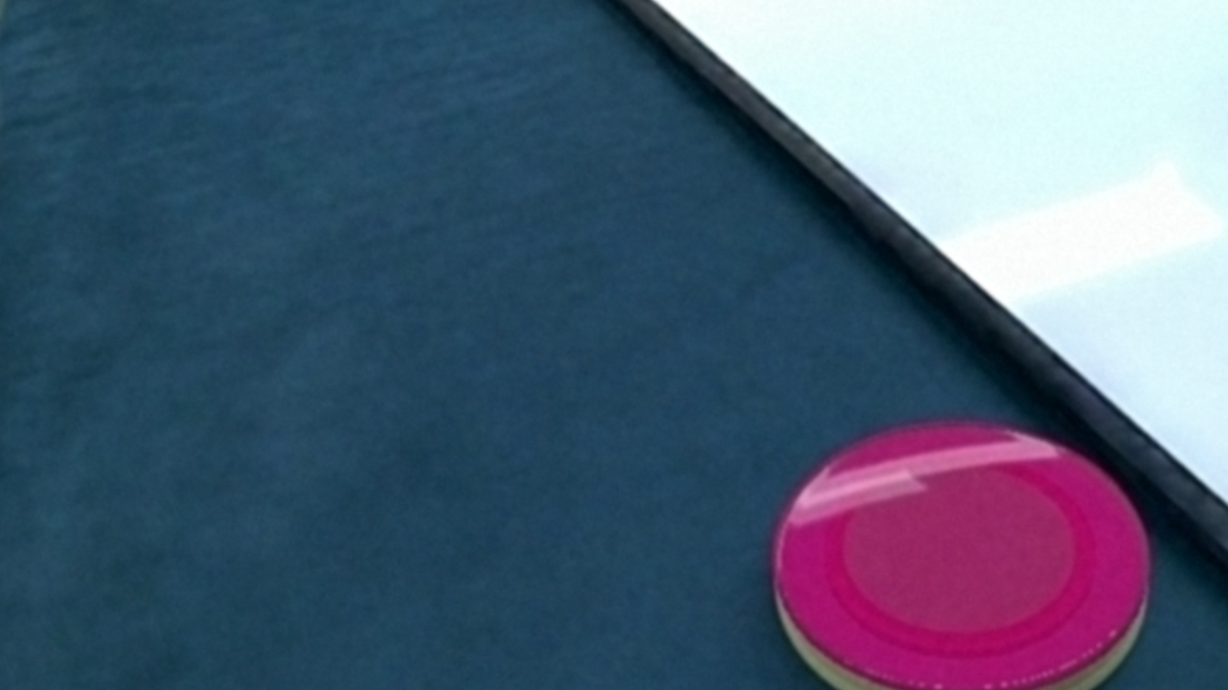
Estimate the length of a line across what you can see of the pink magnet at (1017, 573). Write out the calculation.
Actual size ≈ 3.0 cm
Edge pixels: (774, 573), (1150, 573)
Size in the image = 1150 - 774 = 376 px
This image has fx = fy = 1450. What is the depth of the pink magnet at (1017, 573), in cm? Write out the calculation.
Depth = focal length * actual size / size in the image = 1450 * 3.0 / 376 = 11.6 cm
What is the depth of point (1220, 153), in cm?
16.4
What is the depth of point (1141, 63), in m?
0.182
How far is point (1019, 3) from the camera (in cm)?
19.8
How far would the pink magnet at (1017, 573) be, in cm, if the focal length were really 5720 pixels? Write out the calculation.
Depth = focal length * actual size / size in the image = 5720 * 3.0 / 376 = 45.6 cm
